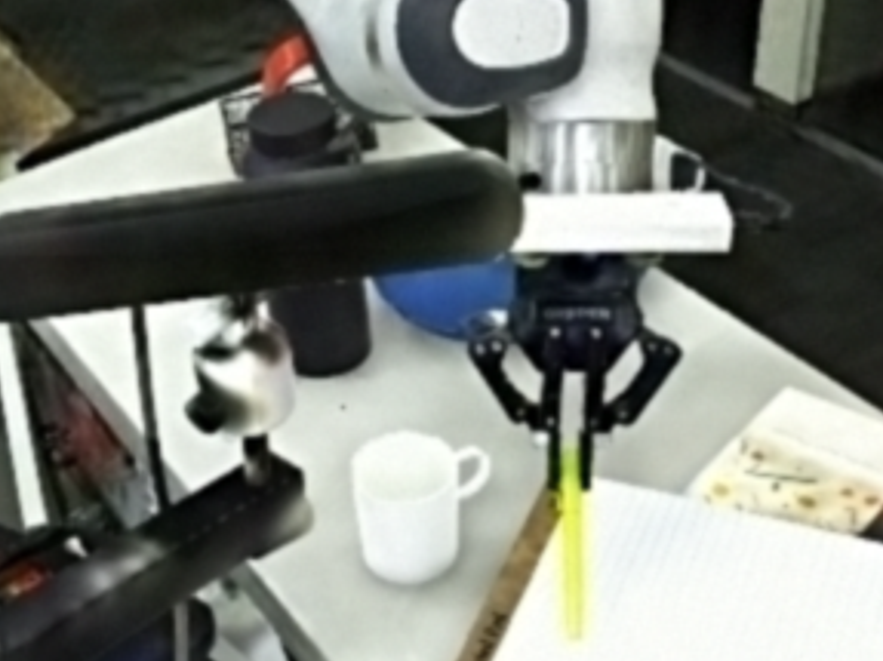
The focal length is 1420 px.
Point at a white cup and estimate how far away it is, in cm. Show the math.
Pixel: (419, 508)
Edge pixels: (419, 434), (419, 581)
Apparent size = 581 − 434 = 147 px
Actual size ≈ 10.1 cm
Distance from the camera = focal length × actual size ÷ apparent size = 1420 × 10.1 ÷ 147 = 97.6 cm
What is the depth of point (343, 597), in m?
0.982
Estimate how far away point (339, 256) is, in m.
0.423
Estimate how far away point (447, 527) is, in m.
0.962
